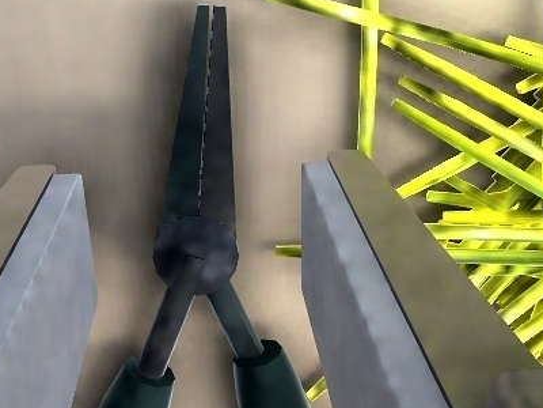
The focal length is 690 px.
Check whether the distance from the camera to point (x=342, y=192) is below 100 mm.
Yes
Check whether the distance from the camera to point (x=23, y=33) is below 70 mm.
No
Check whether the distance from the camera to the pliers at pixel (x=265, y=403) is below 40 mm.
No
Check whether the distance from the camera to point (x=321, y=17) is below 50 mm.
No
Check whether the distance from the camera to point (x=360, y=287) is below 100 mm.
Yes
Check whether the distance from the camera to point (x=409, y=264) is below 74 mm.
Yes
